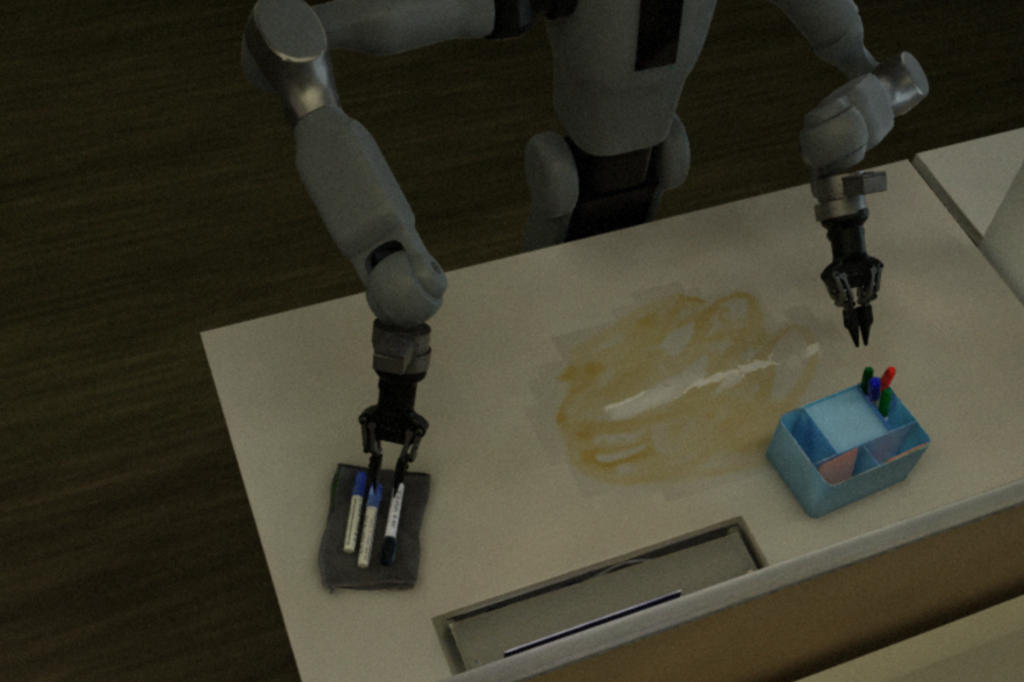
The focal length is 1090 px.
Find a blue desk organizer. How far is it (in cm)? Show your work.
Pixel: (809, 437)
Edges: (778, 475), (914, 416)
Span in the image = sqrt((914 - 778)^2 + (475 - 416)^2) = 148 px
Real span: about 22.5 cm
Distance = focal length * real span / span in the image = 1090 * 22.5 / 148 = 165.7 cm
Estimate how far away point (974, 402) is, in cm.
182.8
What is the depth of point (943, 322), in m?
1.917
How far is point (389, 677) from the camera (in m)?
1.502
